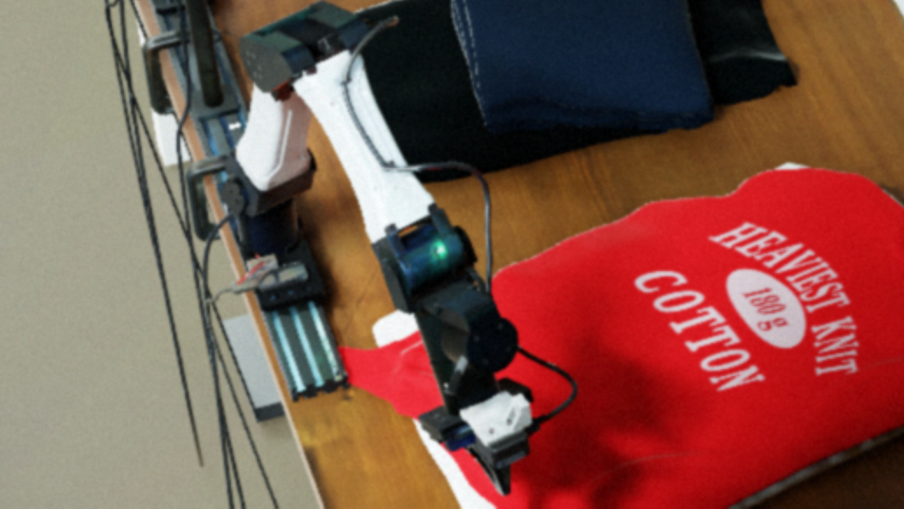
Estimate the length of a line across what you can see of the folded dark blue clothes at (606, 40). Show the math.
Physical span ≈ 25.2 cm
Endpoints: (470, 75), (690, 19)
Span in the image = √((690 − 470)² + (75 − 19)²) = 227 px
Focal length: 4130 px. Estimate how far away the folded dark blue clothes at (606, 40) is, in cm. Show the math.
Depth = focal length × physical span / span in the image = 4130 × 25.2 / 227 = 458.5 cm
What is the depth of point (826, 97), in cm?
456.4
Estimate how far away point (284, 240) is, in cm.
434.8
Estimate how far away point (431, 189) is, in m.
4.49
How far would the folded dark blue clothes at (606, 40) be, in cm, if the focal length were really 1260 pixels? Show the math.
Depth = focal length × physical span / span in the image = 1260 × 25.2 / 227 = 139.9 cm
